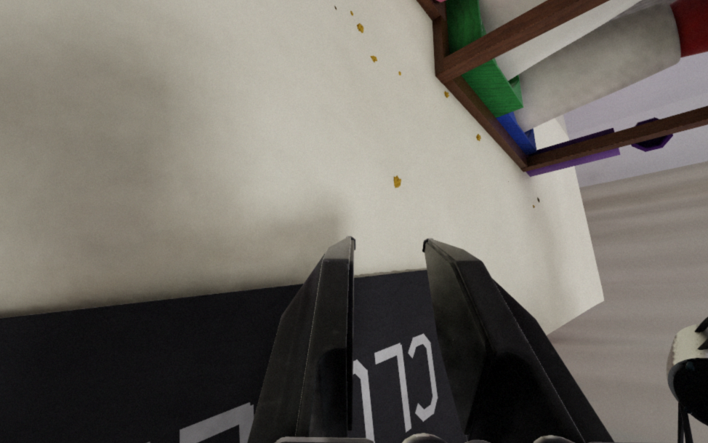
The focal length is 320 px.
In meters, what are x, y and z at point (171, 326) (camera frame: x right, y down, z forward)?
(-0.048, 0.028, 0.084)

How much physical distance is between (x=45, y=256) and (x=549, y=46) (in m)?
0.34

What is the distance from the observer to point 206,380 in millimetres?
88

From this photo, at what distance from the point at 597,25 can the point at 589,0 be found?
7.9 centimetres

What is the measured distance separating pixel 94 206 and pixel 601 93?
402 millimetres

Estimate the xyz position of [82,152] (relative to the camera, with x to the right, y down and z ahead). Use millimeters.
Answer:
(-68, -17, 79)

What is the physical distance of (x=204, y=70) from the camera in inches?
4.24

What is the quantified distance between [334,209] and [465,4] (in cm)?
23.2

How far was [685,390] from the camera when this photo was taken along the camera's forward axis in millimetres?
277

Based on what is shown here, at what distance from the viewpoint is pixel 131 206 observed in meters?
0.09

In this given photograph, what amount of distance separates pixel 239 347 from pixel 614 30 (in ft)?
1.27

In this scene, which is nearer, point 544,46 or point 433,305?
point 433,305

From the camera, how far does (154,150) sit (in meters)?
0.09

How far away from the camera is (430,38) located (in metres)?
0.26

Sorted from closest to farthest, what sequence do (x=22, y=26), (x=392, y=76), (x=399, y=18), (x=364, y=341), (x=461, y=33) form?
(x=22, y=26) → (x=364, y=341) → (x=392, y=76) → (x=399, y=18) → (x=461, y=33)

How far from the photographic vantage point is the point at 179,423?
8.1 centimetres

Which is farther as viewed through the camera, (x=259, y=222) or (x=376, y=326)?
(x=376, y=326)

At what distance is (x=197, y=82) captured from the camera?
0.10 m

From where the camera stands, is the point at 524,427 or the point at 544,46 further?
the point at 544,46

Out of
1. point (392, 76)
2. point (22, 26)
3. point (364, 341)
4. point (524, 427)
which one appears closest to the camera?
point (524, 427)

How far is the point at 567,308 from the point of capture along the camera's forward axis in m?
0.45

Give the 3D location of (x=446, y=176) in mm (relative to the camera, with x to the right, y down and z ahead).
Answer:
(67, -33, 236)

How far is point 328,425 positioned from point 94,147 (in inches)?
3.43
